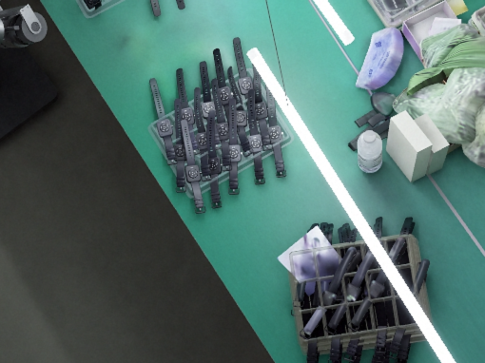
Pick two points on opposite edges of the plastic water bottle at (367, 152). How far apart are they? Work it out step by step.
Actual size ≈ 5.9 cm
Edge pixels: (357, 152), (382, 152)
Size in the image = 382 − 357 = 25 px
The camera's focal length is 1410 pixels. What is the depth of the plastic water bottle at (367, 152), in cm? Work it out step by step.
Depth = focal length × actual size / size in the image = 1410 × 5.9 / 25 = 332.8 cm
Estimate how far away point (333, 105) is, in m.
3.585
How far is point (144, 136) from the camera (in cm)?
361.5
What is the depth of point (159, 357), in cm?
420.4
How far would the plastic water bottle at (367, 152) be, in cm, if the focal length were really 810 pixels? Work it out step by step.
Depth = focal length × actual size / size in the image = 810 × 5.9 / 25 = 191.2 cm
